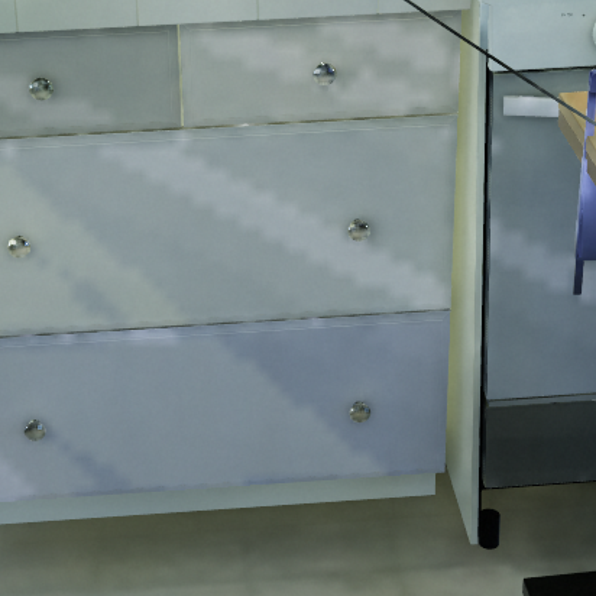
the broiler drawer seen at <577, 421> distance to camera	9.1ft
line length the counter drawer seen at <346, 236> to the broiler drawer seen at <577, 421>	1.4ft
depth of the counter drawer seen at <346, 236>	8.8ft
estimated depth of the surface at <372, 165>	8.7ft
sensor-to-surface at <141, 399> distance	9.2ft
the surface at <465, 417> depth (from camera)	9.3ft
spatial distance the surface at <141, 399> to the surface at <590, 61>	2.7ft
